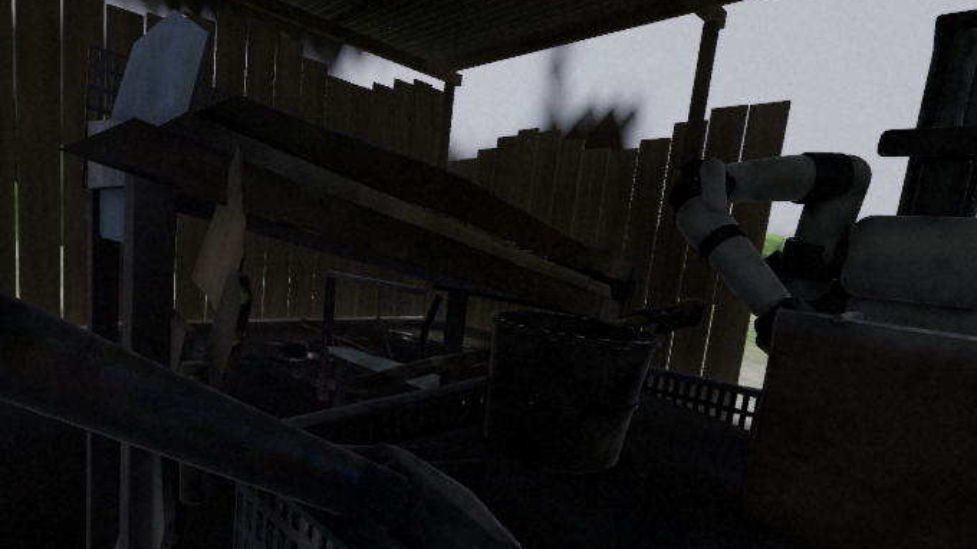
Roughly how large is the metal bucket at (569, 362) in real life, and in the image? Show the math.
Real size ~ 17.6 cm
Edges: (488, 383), (637, 404)
Size in pixels = sqrt((637 - 488)**2 + (404 - 383)**2) = 150 px
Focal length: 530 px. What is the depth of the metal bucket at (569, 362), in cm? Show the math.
Depth = focal length * real size / size in pixels = 530 * 17.6 / 150 = 62.2 cm
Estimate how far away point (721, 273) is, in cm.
80.9
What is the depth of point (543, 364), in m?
0.60
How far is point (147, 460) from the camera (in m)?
0.57
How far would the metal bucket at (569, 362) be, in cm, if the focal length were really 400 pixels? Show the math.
Depth = focal length * real size / size in pixels = 400 * 17.6 / 150 = 46.9 cm
